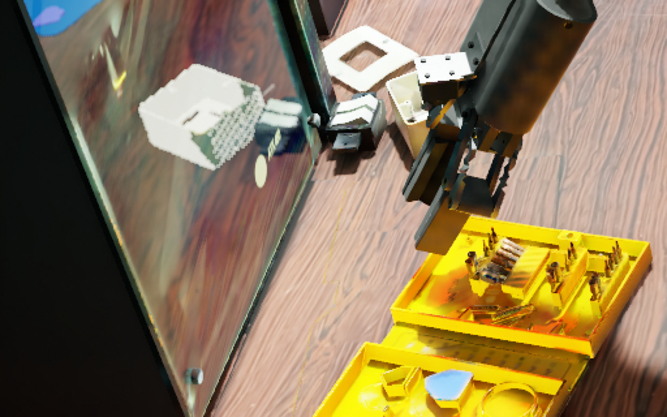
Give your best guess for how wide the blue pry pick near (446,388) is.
0.1 ft
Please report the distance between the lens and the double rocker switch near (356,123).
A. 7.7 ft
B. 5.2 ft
B
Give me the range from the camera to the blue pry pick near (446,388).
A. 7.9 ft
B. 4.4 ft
B
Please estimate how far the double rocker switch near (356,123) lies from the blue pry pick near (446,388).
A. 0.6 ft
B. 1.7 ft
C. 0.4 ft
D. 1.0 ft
D
